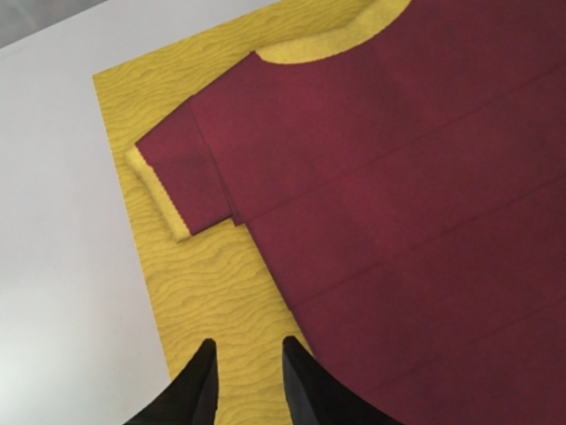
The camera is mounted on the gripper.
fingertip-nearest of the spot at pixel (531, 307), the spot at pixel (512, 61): the spot at pixel (531, 307)
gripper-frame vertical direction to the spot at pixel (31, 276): down
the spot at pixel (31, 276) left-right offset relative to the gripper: left 261 millimeters
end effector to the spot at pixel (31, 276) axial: 202 millimeters
